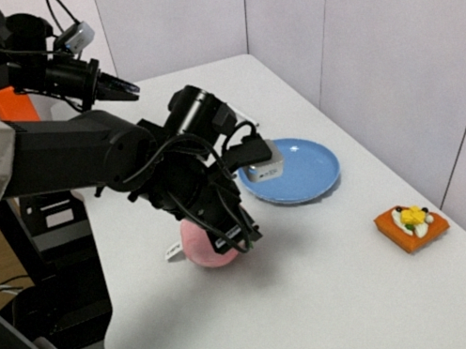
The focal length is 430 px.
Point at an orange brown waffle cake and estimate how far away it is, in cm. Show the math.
Position in the image: (403, 223)
Endpoints: (401, 206), (424, 244)
Apparent size = sqrt((424 - 401)^2 + (244 - 206)^2) = 44 px
Physical size ≈ 7.2 cm
Depth = focal length * physical size / apparent size = 430 * 7.2 / 44 = 70.4 cm
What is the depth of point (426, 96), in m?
0.709
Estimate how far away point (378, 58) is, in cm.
78.7
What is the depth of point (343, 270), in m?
0.683
